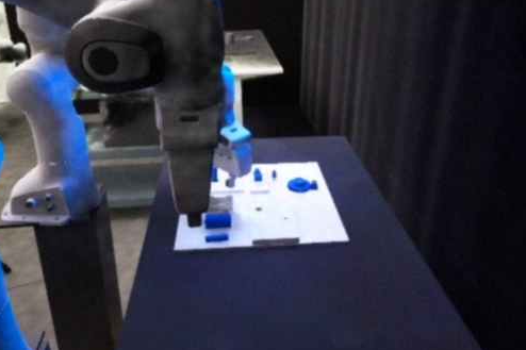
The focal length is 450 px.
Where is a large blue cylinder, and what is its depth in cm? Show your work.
Pixel: (225, 219)
Edge pixels: (204, 221), (230, 220)
Size in pixels = √((230 - 204)² + (221 - 220)²) = 26 px
Actual size ≈ 5.9 cm
Distance = focal length · actual size / size in pixels = 450 · 5.9 / 26 = 102.1 cm
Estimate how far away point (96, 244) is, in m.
1.116
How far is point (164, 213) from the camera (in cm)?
111.2
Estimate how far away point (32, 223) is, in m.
1.055
